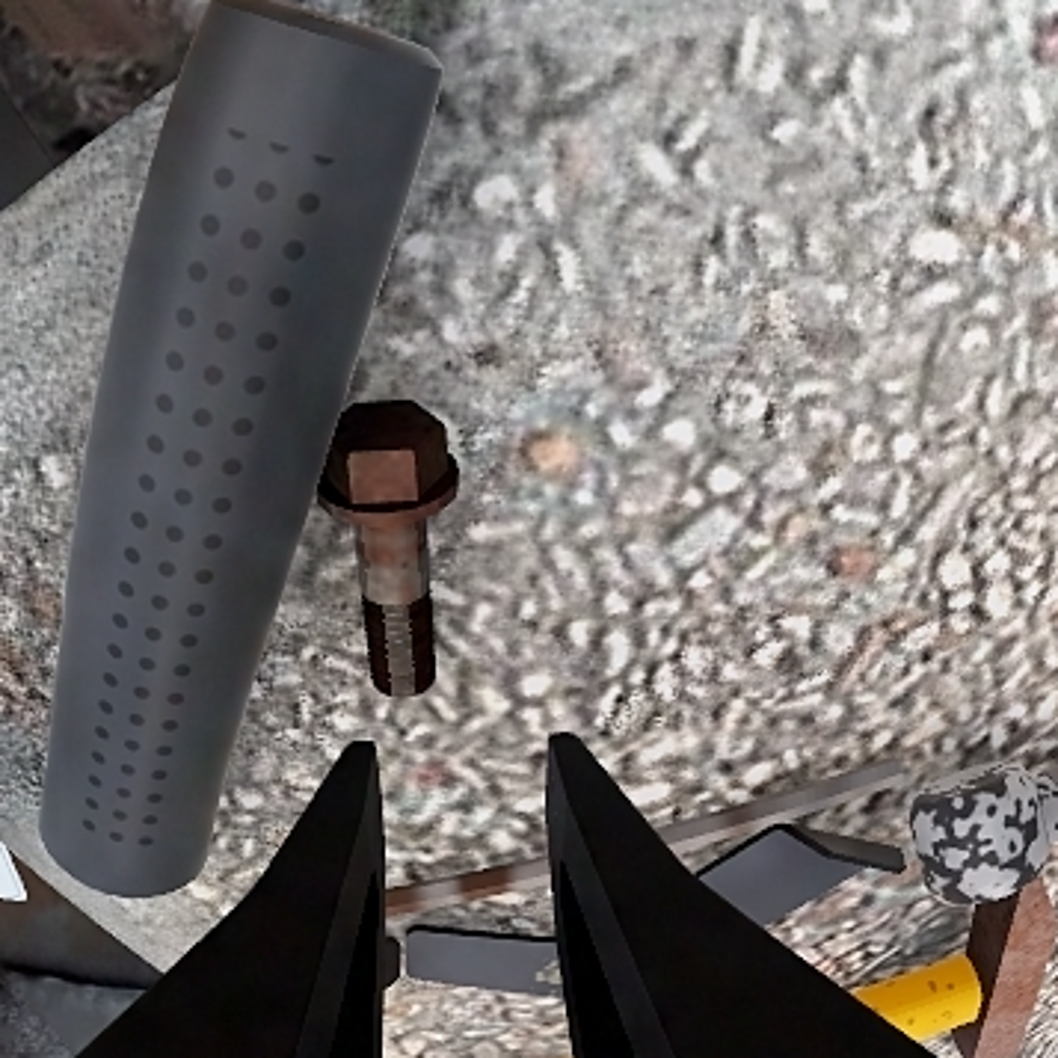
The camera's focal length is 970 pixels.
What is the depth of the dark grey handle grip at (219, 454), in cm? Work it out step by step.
Real size ≈ 2.7 cm
Endpoints: (92, 416), (316, 484)
Size in the image = √((316 - 92)² + (484 - 416)²) = 234 px
Depth = focal length × real size / size in the image = 970 × 2.7 / 234 = 11.2 cm
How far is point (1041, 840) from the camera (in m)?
0.148
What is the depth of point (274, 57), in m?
0.085
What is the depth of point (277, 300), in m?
0.095
